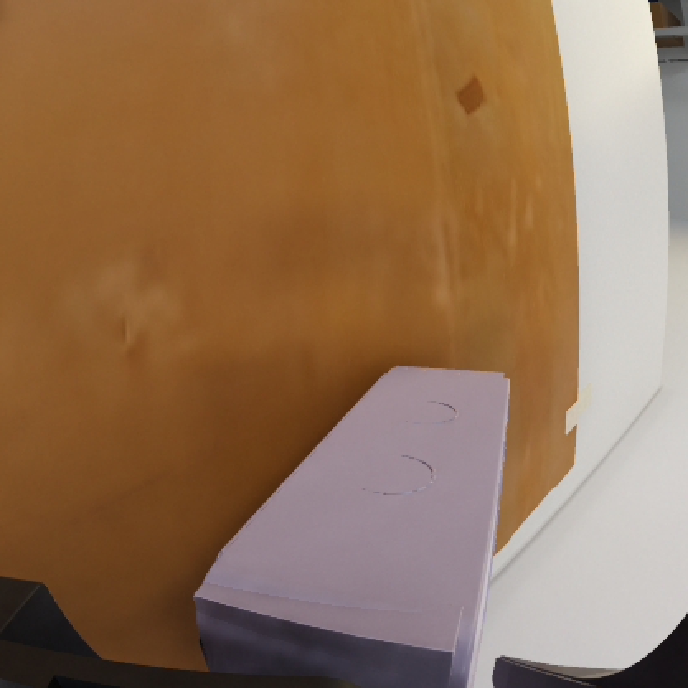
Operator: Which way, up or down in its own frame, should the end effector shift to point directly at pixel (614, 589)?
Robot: down
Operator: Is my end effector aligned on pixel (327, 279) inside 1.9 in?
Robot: nope
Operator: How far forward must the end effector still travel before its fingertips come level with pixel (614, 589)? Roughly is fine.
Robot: about 0.15 m
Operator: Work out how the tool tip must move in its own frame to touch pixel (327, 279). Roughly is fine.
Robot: left: 0.02 m, up: 0.11 m, forward: 0.08 m
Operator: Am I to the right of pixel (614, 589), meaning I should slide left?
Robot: nope
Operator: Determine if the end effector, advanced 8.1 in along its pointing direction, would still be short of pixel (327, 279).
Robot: nope
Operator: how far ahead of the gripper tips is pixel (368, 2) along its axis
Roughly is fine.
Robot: about 0.10 m
